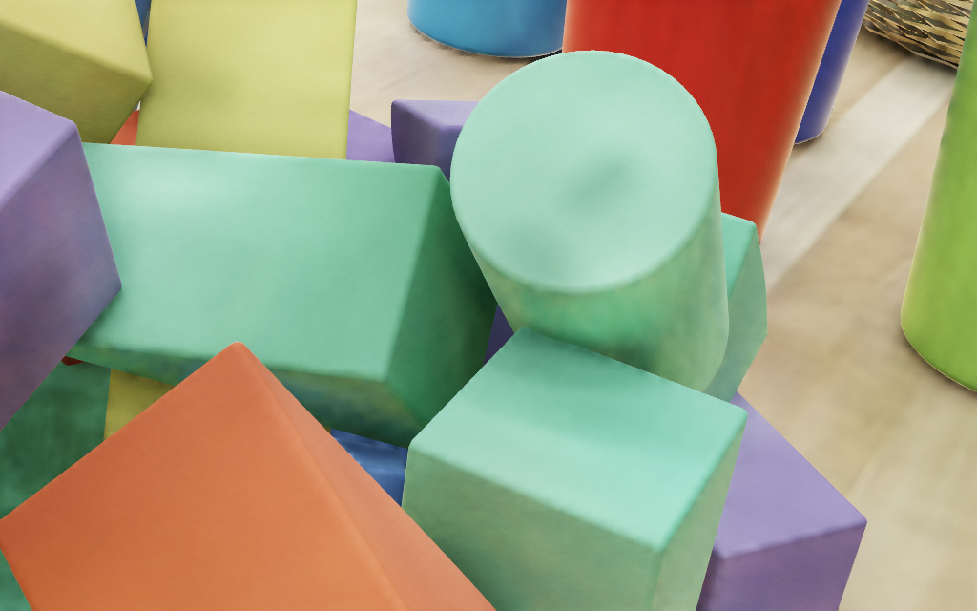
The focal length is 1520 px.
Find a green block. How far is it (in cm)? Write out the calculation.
Pixel: (601, 168)
Opposite edges: (463, 234), (721, 215)
Apparent size = sqrt((721 - 463)**2 + (234 - 215)**2) = 259 px
Physical size ~ 3.6 cm
Distance = focal length * physical size / apparent size = 1520 * 3.6 / 259 = 21.1 cm
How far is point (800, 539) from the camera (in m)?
0.290
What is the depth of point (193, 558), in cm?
17.0
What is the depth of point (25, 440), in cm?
28.2
